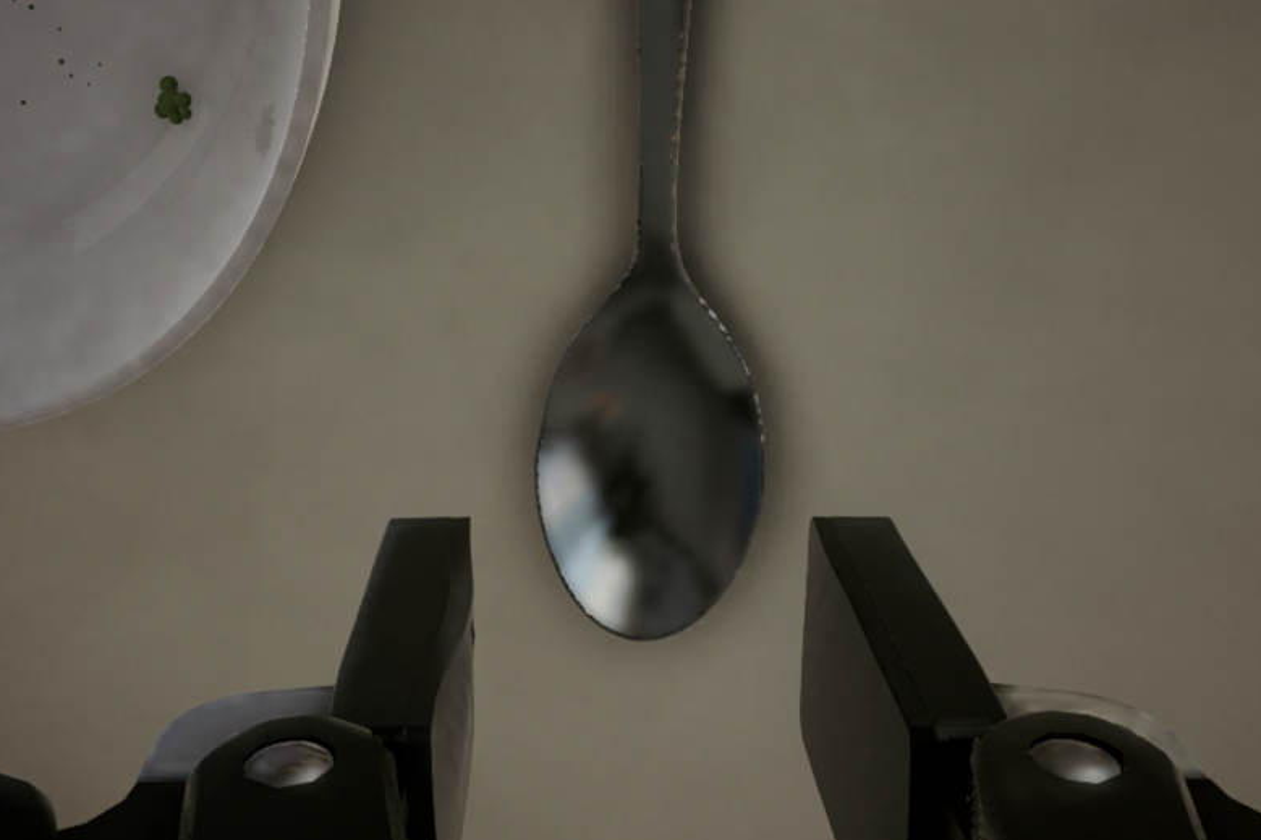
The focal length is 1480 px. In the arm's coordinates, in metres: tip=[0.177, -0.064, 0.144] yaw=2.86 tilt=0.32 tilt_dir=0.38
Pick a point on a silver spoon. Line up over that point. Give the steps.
Silver spoon: at (690, 410)
Where the gripper would land: (795, 159)
Offset right in the picture ≈ -0.015 m
Offset up in the picture ≈ -0.047 m
Picture right, in the arm's axes = (cos(yaw), sin(yaw)) = (cos(2.86), sin(2.86)) = (-0.961, 0.278)
Picture up, in the arm's axes = (-sin(yaw), cos(yaw)) = (-0.278, -0.961)
Move = offset right × picture right + offset up × picture up = -0.015 × (-0.961, 0.278) + (-0.047) × (-0.278, -0.961) = (0.027, 0.041) m
Goal = tip + move = (0.177, -0.064) + (0.027, 0.041) = (0.204, -0.023) m
Length of the move = √(0.027² + 0.041²) = 0.049 m
Lined up before moving (within 0.02 m)? 0.049 ≥ 0.02, so no
